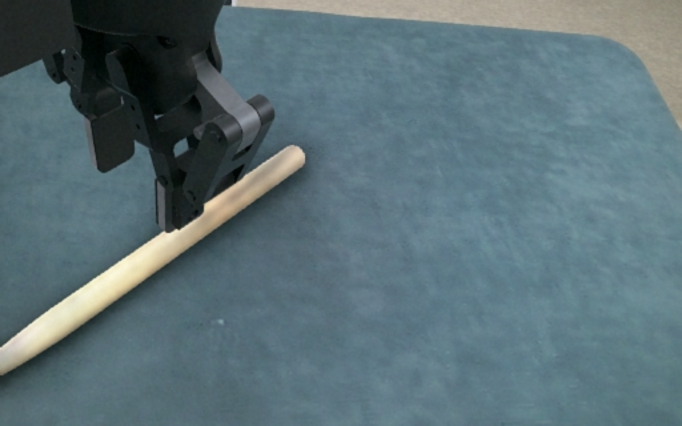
**Question:** Looking at this photo, would you say the wooden drumstick at (20, 348) is nearer to the camera than the surface at (107, 15)?
**Answer:** no

**Question:** What's the distance to the surface at (592, 346) from the camera position, in cm?
**Answer:** Looks like 41.8 cm.

**Question:** Give me the range from the camera to the surface at (536, 282). Measure in cm.
**Answer:** Somewhere near 44.1 cm.

**Question:** whether the surface at (227, 71) is farther from the viewer than the surface at (622, 409)
**Answer:** yes

**Question:** Please report the distance between the lens and the surface at (564, 184). Measure in cm.
**Answer:** It's about 50.0 cm away.

**Question:** How far is the surface at (404, 161) from me, looking through this camera, in cm?
**Answer:** It's about 48.8 cm away.

